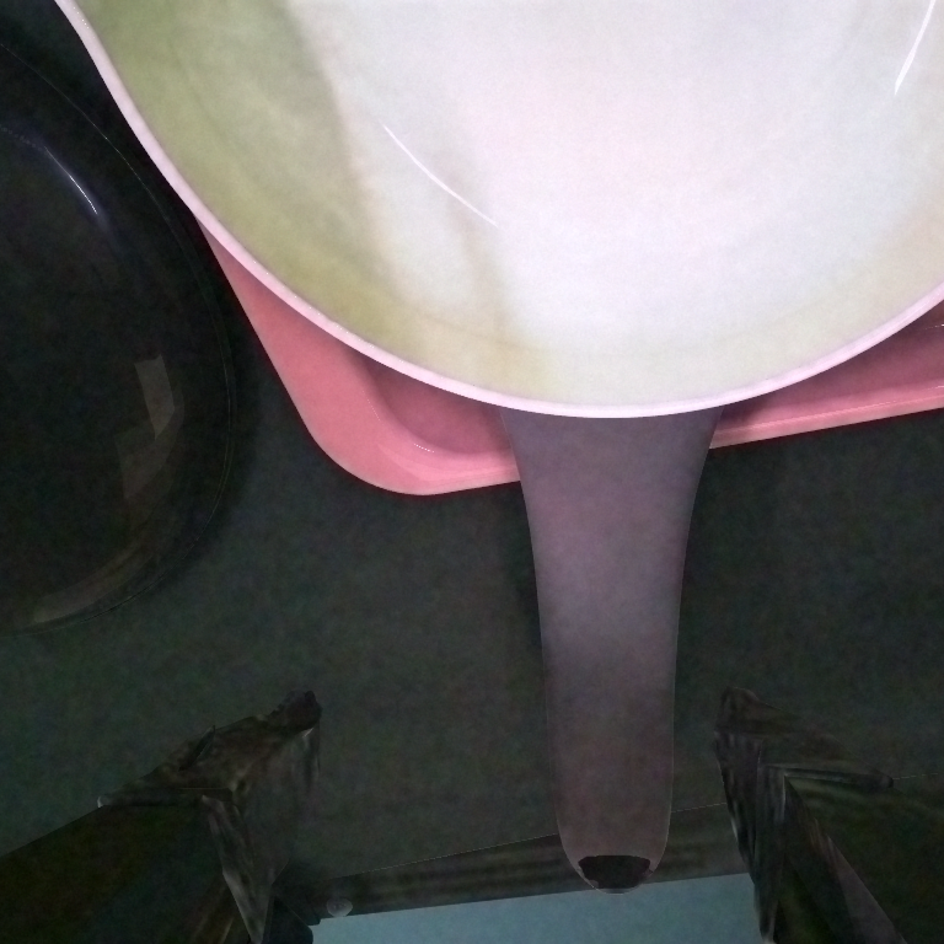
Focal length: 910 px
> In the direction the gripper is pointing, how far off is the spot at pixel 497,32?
36 millimeters
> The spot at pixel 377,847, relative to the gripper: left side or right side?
left
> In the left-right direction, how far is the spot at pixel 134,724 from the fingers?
left by 85 millimeters
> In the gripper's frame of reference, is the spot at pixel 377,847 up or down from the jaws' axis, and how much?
down by 85 millimeters
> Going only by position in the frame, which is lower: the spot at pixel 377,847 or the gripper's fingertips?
the spot at pixel 377,847
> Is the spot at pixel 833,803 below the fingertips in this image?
yes
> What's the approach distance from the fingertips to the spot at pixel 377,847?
46 millimeters
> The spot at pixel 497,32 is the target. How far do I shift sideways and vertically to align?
left by 2 millimeters / up by 85 millimeters
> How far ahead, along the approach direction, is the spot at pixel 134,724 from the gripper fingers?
46 millimeters
